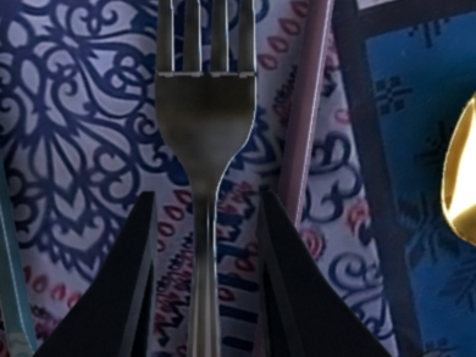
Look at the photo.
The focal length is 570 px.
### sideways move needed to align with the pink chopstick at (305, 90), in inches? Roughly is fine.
About 1 inch right.

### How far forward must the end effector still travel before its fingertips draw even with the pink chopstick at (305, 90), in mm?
22 millimetres.

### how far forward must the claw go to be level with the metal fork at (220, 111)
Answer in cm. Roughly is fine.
2 centimetres from the fingertips.

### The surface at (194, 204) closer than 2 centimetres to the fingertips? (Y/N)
Y.

